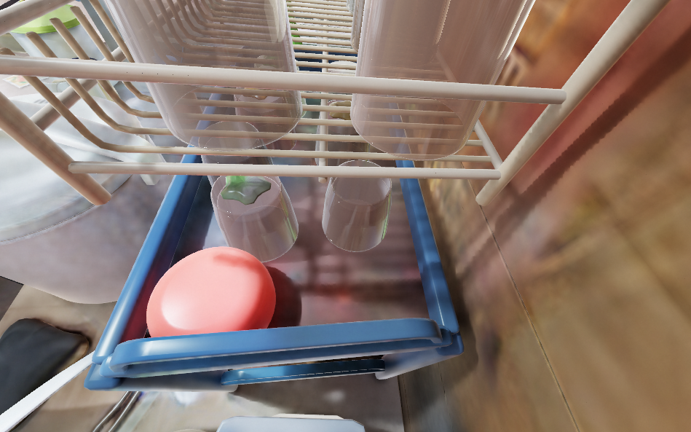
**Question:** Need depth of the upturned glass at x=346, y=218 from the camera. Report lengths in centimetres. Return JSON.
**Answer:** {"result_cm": 20.4}

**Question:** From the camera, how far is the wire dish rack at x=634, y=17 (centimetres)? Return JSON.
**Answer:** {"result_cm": 7.2}

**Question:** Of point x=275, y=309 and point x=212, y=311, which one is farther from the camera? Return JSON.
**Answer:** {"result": "point x=275, y=309"}

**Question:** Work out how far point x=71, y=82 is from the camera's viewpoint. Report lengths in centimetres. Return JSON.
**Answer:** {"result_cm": 11.6}

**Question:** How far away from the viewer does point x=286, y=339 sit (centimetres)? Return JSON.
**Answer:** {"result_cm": 13.7}

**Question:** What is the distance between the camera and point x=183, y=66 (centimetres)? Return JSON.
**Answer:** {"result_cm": 8.5}

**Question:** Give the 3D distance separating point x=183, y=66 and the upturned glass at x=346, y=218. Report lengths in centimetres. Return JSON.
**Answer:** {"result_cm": 14.0}

